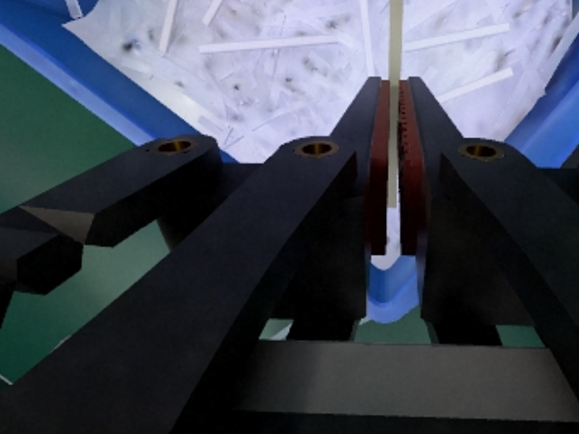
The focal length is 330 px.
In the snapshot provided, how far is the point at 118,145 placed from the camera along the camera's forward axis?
258mm

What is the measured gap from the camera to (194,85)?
0.178 meters

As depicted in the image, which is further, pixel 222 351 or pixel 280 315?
pixel 280 315

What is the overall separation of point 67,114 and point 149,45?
10.8 cm

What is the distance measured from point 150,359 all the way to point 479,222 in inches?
1.13

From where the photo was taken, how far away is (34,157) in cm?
27.8

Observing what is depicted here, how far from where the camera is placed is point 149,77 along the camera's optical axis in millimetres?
188

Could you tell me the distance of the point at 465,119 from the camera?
137 millimetres

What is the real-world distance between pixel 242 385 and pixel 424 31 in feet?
0.532

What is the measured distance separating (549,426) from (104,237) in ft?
0.132

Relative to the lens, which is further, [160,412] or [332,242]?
[332,242]

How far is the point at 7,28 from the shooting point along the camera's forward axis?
0.168m

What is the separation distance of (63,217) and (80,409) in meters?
0.023

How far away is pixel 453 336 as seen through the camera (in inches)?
1.90

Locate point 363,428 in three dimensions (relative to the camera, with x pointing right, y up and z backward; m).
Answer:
(0.005, -0.013, -0.019)

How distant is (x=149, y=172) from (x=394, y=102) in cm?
9.3

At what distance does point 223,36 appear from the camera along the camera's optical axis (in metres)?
0.181

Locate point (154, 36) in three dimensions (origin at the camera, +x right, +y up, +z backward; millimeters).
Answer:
(-58, 88, -184)

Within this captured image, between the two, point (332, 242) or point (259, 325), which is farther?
point (332, 242)

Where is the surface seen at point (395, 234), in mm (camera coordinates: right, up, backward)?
(57, -9, -160)

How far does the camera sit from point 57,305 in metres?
0.298
